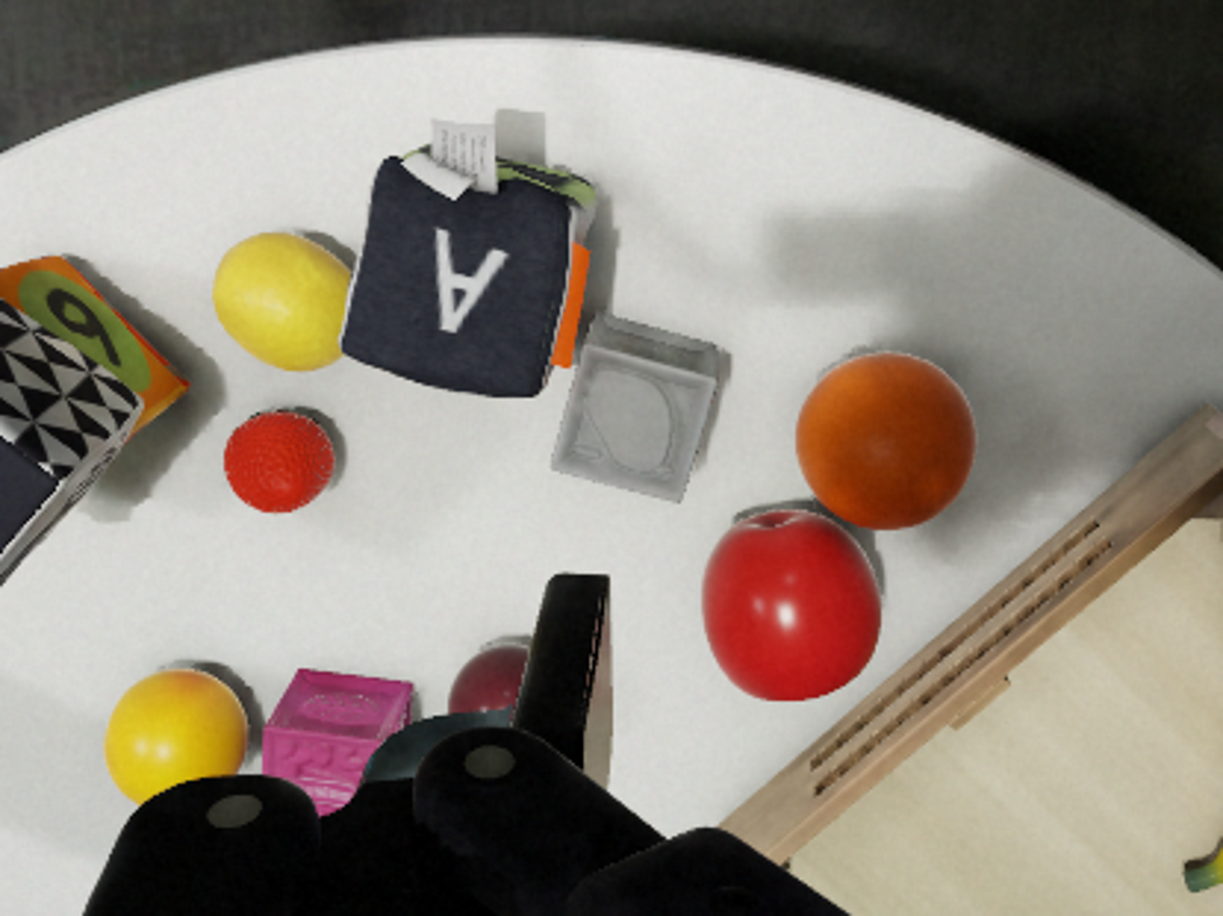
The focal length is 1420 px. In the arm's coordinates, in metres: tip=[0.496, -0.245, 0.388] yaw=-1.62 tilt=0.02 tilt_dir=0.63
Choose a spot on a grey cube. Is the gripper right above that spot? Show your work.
Grey cube: pixel (640, 407)
Where the gripper would land: (790, 149)
Gap right in the image ≈ -0.058 m
Gap up in the image ≈ -0.093 m
Image right, in the arm's axes = (cos(yaw), sin(yaw)) = (cos(-1.62), sin(-1.62)) = (-0.049, -0.999)
Image up, in the arm's axes = (-sin(yaw), cos(yaw)) = (0.999, -0.049)
Move = gap right × image right + gap up × image up = -0.058 × (-0.049, -0.999) + (-0.093) × (0.999, -0.049) = (-0.090, 0.062) m
New position = tip + move = (0.496, -0.245) + (-0.090, 0.062) = (0.406, -0.183) m
Length of the move = √((-0.090)² + 0.062²) = 0.109 m
Lined up (within 0.02 m)? 0.109 ≥ 0.02, so no
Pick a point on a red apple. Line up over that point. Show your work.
Red apple: pixel (808, 643)
Where the gripper would land: (790, 149)
Gap right in the image ≈ 0.008 m
Gap up in the image ≈ -0.182 m
Image right, in the arm's axes = (cos(yaw), sin(yaw)) = (cos(-1.62), sin(-1.62)) = (-0.049, -0.999)
Image up, in the arm's axes = (-sin(yaw), cos(yaw)) = (0.999, -0.049)
Move = gap right × image right + gap up × image up = 0.008 × (-0.049, -0.999) + (-0.182) × (0.999, -0.049) = (-0.182, 0.001) m
New position = tip + move = (0.496, -0.245) + (-0.182, 0.001) = (0.314, -0.244) m
Length of the move = √((-0.182)² + 0.001²) = 0.182 m
Already lined up (within 0.02 m)? 0.182 ≥ 0.02, so no
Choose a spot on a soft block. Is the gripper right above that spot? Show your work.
Soft block: pixel (425, 275)
Where the gripper would land: (790, 149)
Gap right in the image ≈ -0.134 m
Gap up in the image ≈ -0.036 m
Image right, in the arm's axes = (cos(yaw), sin(yaw)) = (cos(-1.62), sin(-1.62)) = (-0.049, -0.999)
Image up, in the arm's axes = (-sin(yaw), cos(yaw)) = (0.999, -0.049)
Move = gap right × image right + gap up × image up = -0.134 × (-0.049, -0.999) + (-0.036) × (0.999, -0.049) = (-0.029, 0.136) m
New position = tip + move = (0.496, -0.245) + (-0.029, 0.136) = (0.467, -0.109) m
Length of the move = √((-0.029)² + 0.136²) = 0.139 m
Lined up (within 0.02 m)? 0.139 ≥ 0.02, so no
